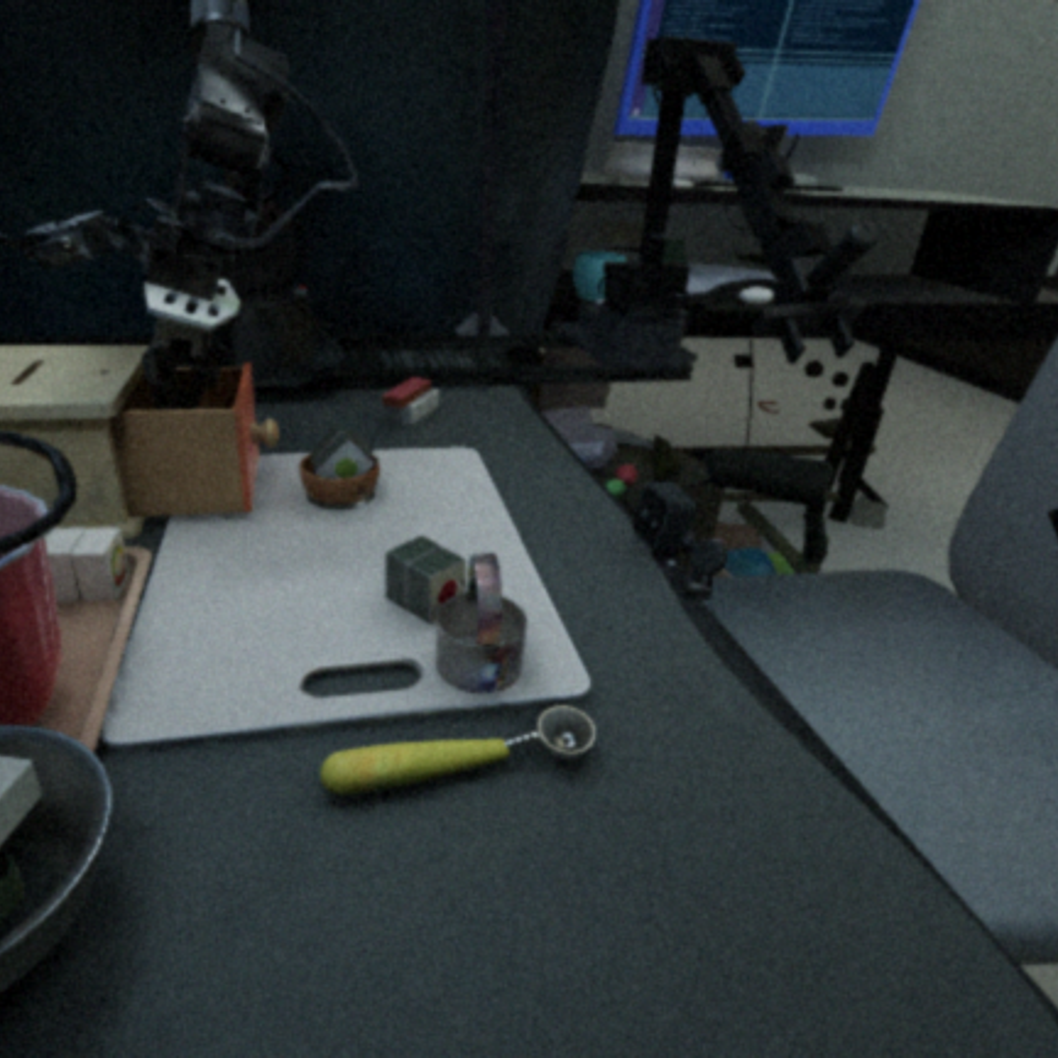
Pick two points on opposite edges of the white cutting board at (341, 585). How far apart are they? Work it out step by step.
Real size: about 27.5 cm
Edge pixels: (139, 608), (533, 565)
Size in the image = sqrt((533 - 139)^2 + (608 - 565)^2) = 396 px
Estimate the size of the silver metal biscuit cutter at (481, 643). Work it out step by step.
Real size: about 8.2 cm
Edge pixels: (481, 553), (481, 693)
Size in the image = 693 - 553 = 140 px
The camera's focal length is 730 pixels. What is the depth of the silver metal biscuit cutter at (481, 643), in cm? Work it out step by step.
Distance = focal length * real size / size in the image = 730 * 8.2 / 140 = 42.8 cm
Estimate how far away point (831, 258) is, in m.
0.628
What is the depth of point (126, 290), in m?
0.995
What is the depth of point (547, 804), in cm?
36.5
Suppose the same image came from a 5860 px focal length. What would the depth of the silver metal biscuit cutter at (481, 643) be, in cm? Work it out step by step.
Distance = focal length * real size / size in the image = 5860 * 8.2 / 140 = 343.2 cm
